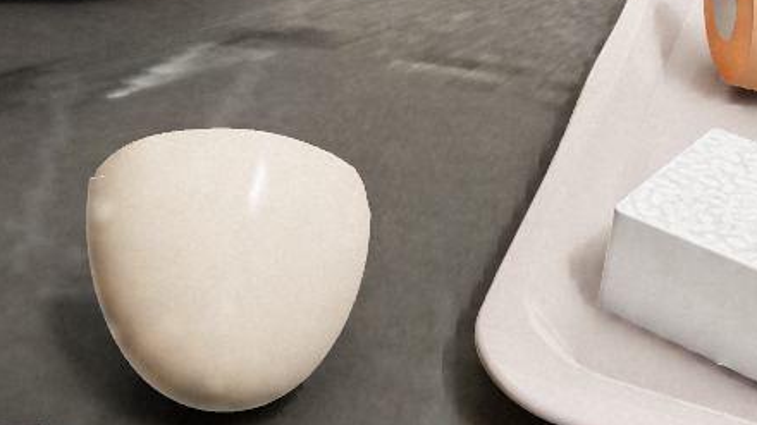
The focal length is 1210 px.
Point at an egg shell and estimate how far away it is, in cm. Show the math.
Location: (205, 279)
Edge pixels: (227, 129), (227, 410)
Size in the image = 410 - 129 = 281 px
Real size: about 4.0 cm
Distance from the camera = focal length * real size / size in the image = 1210 * 4.0 / 281 = 17.2 cm
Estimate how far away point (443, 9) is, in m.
0.306
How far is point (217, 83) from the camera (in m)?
0.269
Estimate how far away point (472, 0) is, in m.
0.311
